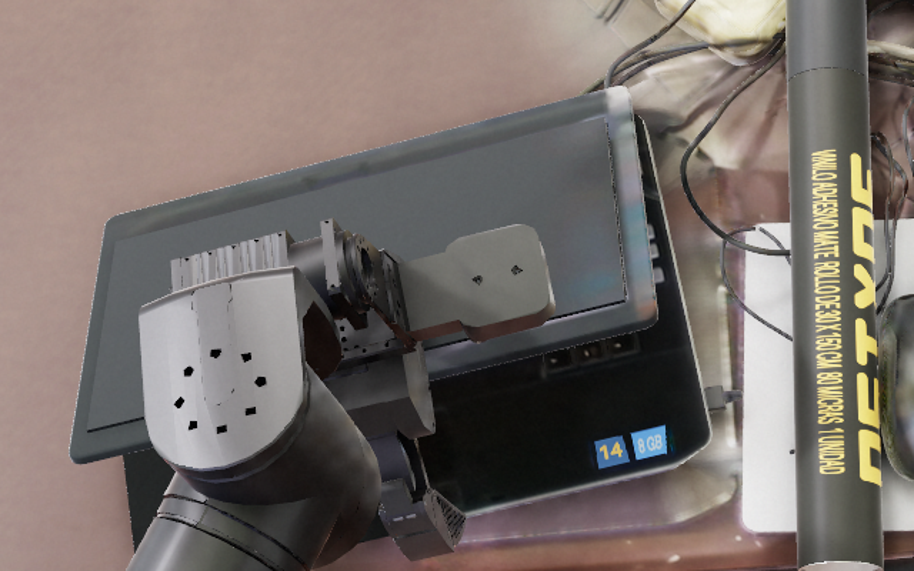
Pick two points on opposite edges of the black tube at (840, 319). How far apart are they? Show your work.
True size ≈ 4.8 cm
Endpoints: (792, 321), (875, 319)
Size in pixels = sqrt((875 - 792)^2 + (321 - 319)^2) = 83 px
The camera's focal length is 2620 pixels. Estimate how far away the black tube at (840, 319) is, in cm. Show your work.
Depth = focal length * true size / size in pixels = 2620 * 4.8 / 83 = 151.5 cm
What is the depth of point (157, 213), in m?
1.672
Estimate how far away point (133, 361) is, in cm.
154.8
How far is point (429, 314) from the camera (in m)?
1.297
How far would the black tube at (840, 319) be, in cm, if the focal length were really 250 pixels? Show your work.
Depth = focal length * true size / size in pixels = 250 * 4.8 / 83 = 14.5 cm
